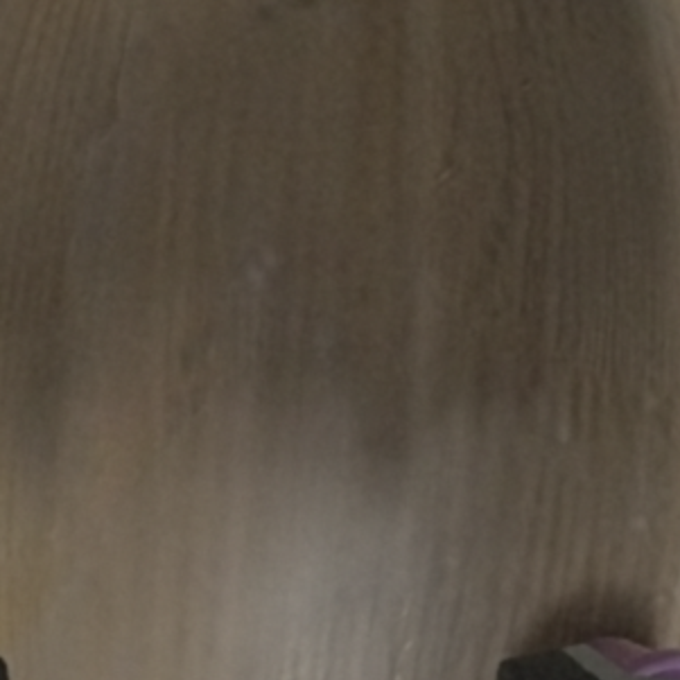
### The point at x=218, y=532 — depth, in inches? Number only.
6.0

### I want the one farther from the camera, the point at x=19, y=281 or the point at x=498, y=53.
point at x=498, y=53

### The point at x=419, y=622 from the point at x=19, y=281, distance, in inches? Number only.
6.0

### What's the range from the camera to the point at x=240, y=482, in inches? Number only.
6.1

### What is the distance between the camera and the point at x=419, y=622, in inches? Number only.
6.2

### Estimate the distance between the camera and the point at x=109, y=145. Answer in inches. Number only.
6.3

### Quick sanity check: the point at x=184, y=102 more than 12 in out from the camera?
no

